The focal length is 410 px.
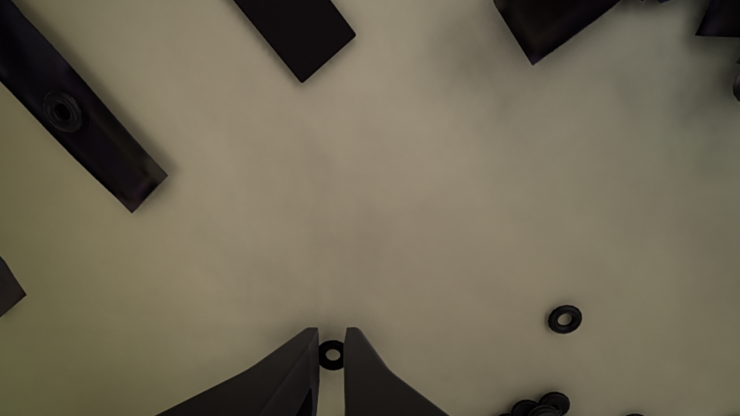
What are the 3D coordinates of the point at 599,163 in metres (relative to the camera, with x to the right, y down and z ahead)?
(0.052, -0.010, 0.093)

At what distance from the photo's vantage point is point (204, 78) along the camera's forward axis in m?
0.087

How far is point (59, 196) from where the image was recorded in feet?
0.311

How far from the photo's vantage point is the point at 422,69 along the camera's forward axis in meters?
0.086

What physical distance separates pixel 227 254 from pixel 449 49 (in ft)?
0.229

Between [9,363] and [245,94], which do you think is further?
[9,363]

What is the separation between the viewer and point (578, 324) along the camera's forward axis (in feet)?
0.343

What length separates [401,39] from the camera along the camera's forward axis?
0.084m

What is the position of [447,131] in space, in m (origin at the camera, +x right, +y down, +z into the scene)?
(0.017, -0.017, 0.091)

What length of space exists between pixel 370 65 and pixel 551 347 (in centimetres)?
8.6

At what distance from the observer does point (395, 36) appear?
84mm

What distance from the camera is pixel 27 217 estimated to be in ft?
0.316

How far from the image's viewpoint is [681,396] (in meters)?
0.115

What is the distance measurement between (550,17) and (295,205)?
6.4cm

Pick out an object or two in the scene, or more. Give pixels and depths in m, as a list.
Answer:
- black strip [298, 31]: 0.082 m
- small black ring [55, 116]: 0.085 m

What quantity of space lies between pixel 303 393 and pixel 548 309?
66 mm
